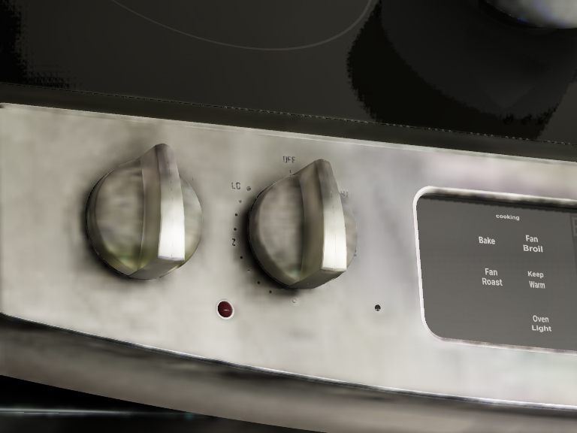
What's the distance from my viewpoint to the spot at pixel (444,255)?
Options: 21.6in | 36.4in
36.4in
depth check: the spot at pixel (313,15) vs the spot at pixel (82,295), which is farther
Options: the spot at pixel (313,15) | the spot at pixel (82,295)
the spot at pixel (313,15)
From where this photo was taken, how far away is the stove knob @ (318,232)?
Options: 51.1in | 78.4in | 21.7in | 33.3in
33.3in
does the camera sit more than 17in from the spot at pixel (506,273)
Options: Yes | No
Yes
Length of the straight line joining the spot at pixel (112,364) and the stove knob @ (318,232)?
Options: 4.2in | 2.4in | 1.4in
4.2in
